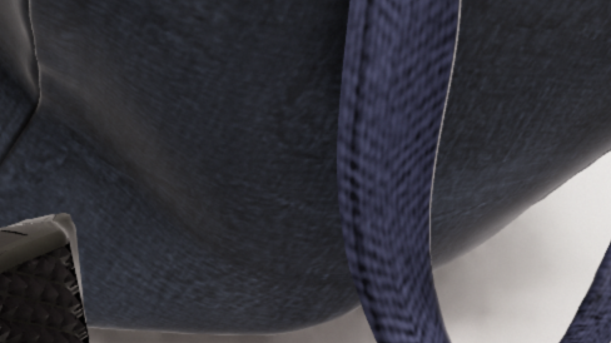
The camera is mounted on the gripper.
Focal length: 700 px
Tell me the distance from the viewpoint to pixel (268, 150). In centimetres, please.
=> About 13.9 centimetres.
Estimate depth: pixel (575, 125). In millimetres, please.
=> About 182 millimetres.
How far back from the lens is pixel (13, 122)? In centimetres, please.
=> About 17.0 centimetres.
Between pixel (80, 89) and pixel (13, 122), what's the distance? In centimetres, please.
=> About 3.2 centimetres.
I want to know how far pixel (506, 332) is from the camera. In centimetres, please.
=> About 30.0 centimetres.
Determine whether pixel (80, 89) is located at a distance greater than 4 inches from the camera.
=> Yep.
